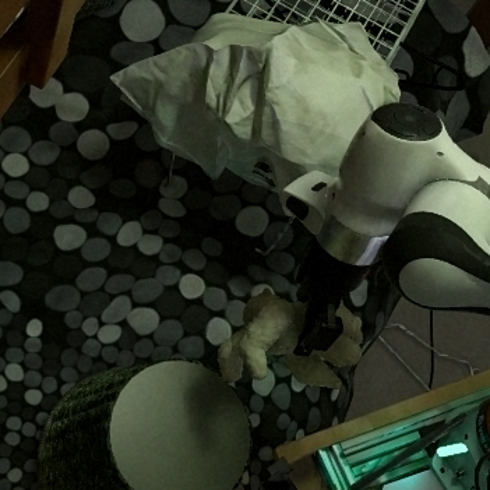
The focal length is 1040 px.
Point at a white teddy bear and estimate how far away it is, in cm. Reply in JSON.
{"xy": [279, 323], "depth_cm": 122.3}
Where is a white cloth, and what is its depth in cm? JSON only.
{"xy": [302, 123], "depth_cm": 139.6}
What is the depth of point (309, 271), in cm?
117.7
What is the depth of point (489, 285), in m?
0.983
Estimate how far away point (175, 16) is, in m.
1.903
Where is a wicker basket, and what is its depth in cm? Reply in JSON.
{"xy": [168, 468], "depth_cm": 129.6}
